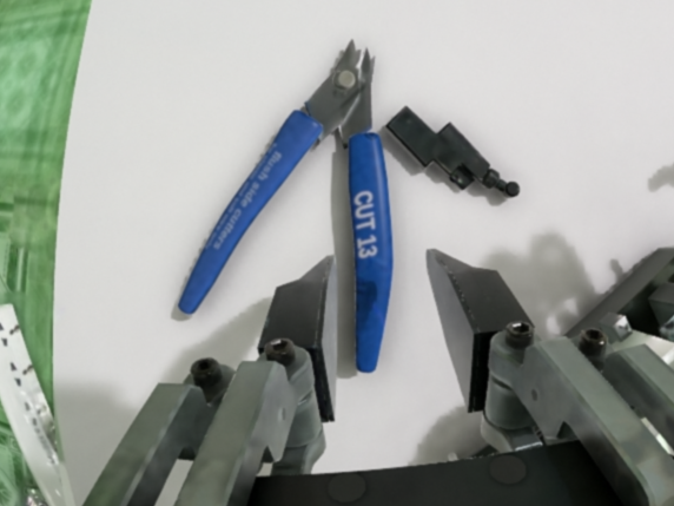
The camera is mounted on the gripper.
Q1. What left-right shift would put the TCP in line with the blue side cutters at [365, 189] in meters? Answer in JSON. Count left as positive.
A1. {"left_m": 0.004}

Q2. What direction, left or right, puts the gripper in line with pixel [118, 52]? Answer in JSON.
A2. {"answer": "left"}

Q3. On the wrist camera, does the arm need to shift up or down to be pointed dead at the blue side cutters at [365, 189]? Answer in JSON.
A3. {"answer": "up"}

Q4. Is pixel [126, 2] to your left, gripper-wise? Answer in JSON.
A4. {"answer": true}

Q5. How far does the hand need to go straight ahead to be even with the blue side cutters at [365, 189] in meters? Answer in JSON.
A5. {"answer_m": 0.032}

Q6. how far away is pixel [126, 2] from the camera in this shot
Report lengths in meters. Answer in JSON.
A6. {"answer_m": 0.159}

